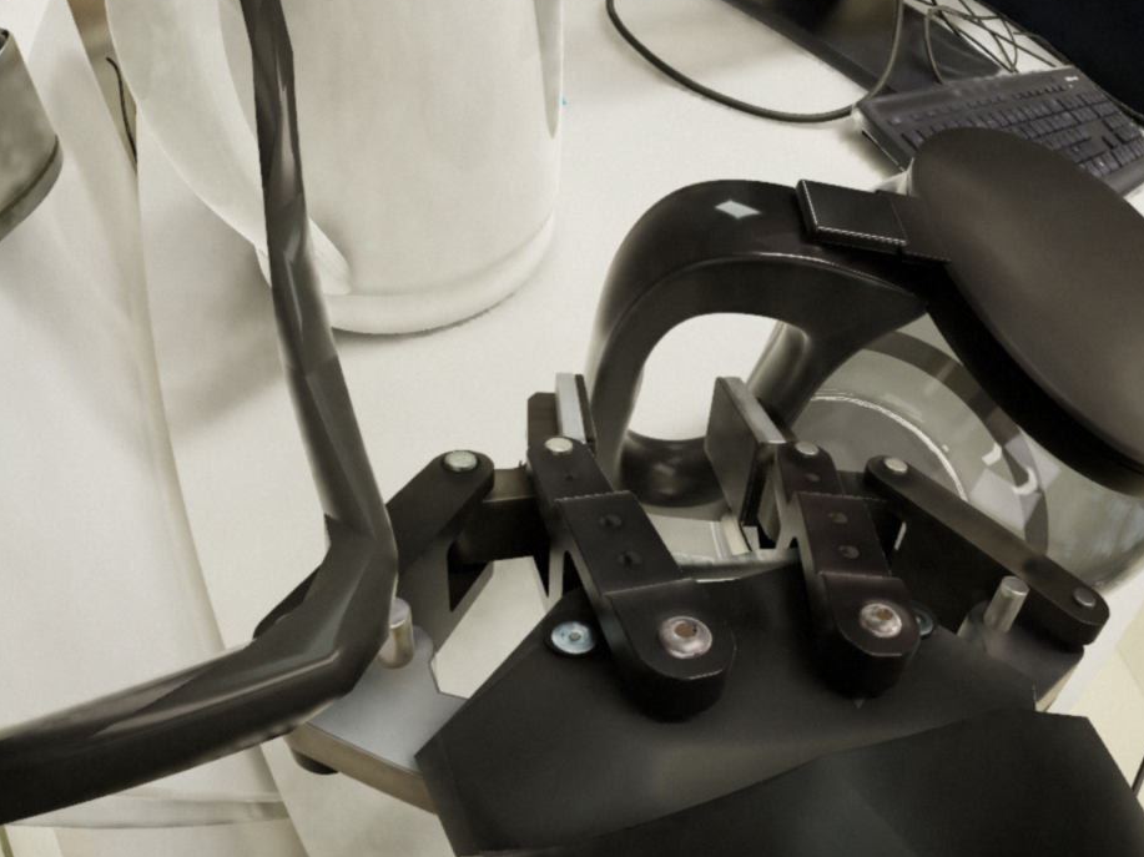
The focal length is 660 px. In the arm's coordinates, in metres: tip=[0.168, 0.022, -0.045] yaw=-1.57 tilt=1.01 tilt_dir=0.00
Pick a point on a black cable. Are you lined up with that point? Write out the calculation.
Black cable: pixel (633, 43)
Going straight down, the gripper lands at: (619, 485)
Error right in the image ≈ 0.038 m
Error up in the image ≈ 0.375 m
Image right, in the arm's axes = (cos(yaw), sin(yaw)) = (cos(-1.57), sin(-1.57)) = (0.001, -1.000)
Image up, in the arm's axes = (-sin(yaw), cos(yaw)) = (1.000, 0.001)
Move = error right · image right + error up · image up = 0.038 · (0.001, -1.000) + 0.375 · (1.000, 0.001) = (0.375, -0.038) m
Goal = tip + move = (0.168, 0.022) + (0.375, -0.038) = (0.543, -0.016) m
Length of the move = √(0.375² + (-0.038)²) = 0.377 m
Lined up (within 0.02 m)? 0.377 ≥ 0.02, so no
